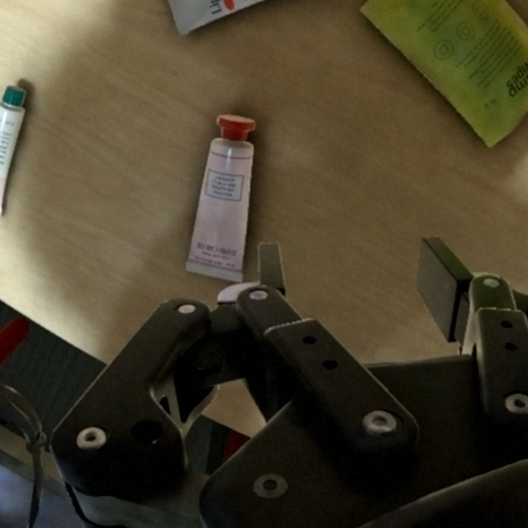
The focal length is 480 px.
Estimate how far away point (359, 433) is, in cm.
6.9
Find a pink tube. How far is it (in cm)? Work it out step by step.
Position in the image: (223, 174)
Edges: (200, 202), (247, 212)
Span in the image = sqrt((247 - 200)**2 + (212 - 202)**2) = 48 px
Physical span ~ 2.3 cm
Depth = focal length * physical span / span in the image = 480 * 2.3 / 48 = 23.0 cm
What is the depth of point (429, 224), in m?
0.240
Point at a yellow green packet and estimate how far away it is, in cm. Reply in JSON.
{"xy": [498, 85], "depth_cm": 20.4}
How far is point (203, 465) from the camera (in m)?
1.208
